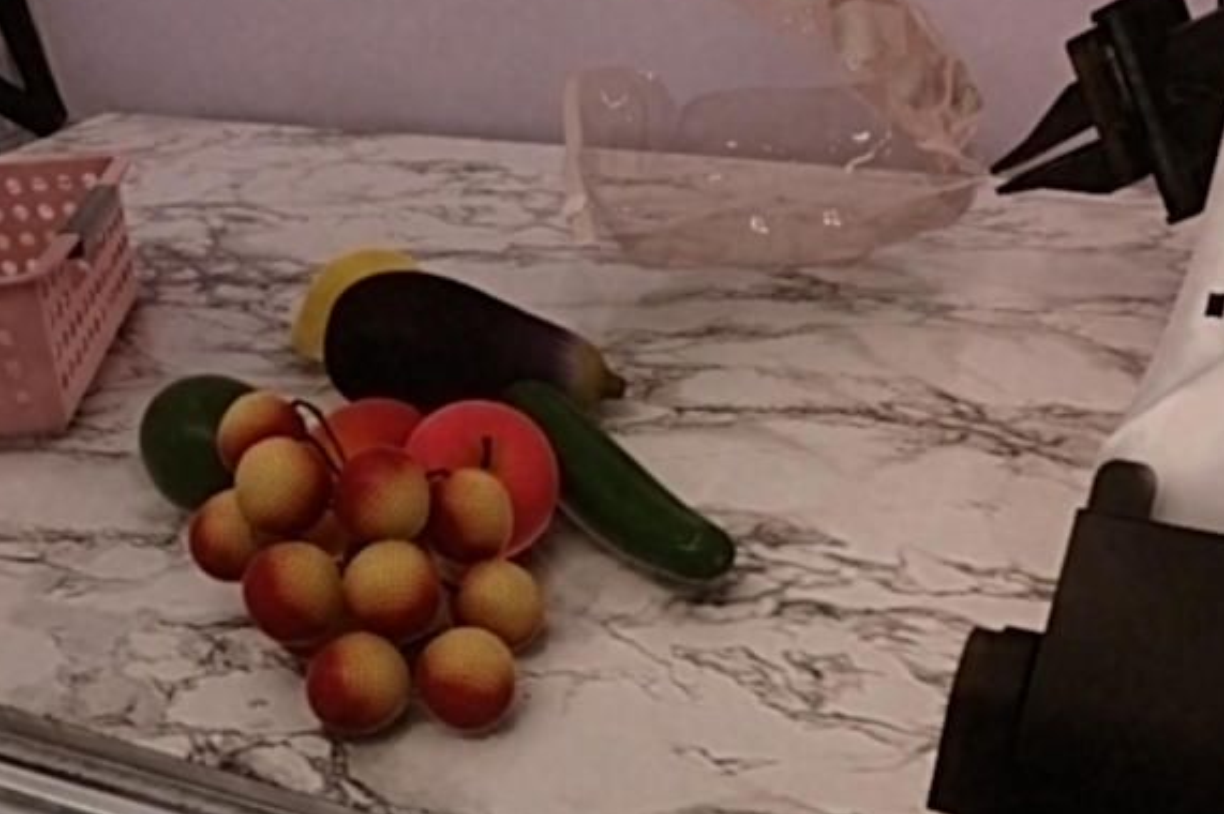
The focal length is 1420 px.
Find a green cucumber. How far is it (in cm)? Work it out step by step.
Position in the image: (601, 487)
Endpoints: (580, 525), (636, 458)
Apparent size = sqrt((636 - 580)^2 + (525 - 458)^2) = 87 px
Actual size ≈ 3.7 cm
Distance from the camera = focal length * actual size / apparent size = 1420 * 3.7 / 87 = 60.4 cm
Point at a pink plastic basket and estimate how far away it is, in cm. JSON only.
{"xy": [41, 324], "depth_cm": 68.0}
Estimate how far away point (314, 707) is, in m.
0.487
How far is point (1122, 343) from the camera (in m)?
0.729
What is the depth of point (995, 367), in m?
0.715
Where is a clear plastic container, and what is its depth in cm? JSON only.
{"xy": [828, 1], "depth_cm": 68.8}
